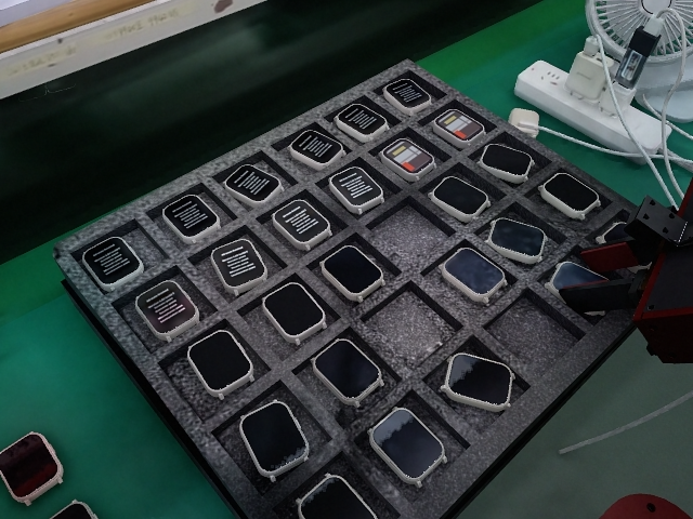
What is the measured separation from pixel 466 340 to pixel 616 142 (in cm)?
38.3

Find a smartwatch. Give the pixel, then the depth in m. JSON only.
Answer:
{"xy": [460, 271], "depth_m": 0.519}

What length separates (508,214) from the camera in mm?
577

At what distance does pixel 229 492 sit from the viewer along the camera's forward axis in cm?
44.0

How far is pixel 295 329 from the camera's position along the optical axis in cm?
48.0

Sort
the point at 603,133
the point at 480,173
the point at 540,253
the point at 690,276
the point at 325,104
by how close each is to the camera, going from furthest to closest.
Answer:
the point at 603,133 → the point at 325,104 → the point at 480,173 → the point at 540,253 → the point at 690,276

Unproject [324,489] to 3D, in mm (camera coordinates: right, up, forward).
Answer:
(-15, -152, 406)

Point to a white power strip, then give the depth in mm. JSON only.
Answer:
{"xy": [587, 116], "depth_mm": 725}

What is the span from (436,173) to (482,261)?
4.29 inches

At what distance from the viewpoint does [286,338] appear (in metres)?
0.48

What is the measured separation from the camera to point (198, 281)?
50.4 centimetres

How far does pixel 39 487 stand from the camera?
46.3 centimetres

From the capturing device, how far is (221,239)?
1.749ft

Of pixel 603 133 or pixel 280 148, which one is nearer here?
pixel 280 148

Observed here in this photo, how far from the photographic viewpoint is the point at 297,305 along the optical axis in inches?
19.42

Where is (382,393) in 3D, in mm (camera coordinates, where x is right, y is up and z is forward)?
(27, -101, 463)

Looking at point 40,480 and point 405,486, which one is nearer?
point 405,486

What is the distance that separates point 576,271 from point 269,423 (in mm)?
286

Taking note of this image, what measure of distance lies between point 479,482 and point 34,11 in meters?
0.45
